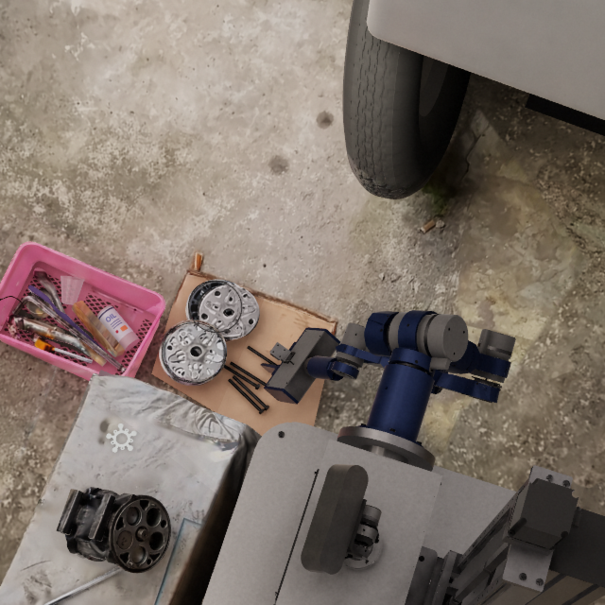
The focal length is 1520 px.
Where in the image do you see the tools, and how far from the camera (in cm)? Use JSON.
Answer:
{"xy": [22, 324], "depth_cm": 310.9}

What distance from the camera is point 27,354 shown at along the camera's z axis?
10.244ft

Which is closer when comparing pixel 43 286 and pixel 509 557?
pixel 509 557

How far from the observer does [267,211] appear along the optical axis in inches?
127.52

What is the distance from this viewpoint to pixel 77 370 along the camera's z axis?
305.7cm

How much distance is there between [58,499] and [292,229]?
2.639ft

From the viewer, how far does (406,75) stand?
2704 mm

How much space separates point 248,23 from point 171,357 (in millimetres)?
816

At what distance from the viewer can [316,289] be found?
3.19m

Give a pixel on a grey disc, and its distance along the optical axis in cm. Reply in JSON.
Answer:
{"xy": [220, 298], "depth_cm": 312.2}

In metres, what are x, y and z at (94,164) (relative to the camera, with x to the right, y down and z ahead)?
(-0.448, -0.298, 3.260)

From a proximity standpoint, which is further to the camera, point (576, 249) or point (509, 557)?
point (576, 249)

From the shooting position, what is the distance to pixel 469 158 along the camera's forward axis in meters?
3.29

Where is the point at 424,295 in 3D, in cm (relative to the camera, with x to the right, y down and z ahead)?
(25.8, -1.5, 319.1)

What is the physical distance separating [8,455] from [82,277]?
1.293 ft

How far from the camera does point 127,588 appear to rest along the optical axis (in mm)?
2739

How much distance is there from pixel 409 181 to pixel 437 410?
0.49m

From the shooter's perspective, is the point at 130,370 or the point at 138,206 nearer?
the point at 130,370

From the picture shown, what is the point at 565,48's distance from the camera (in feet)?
7.91
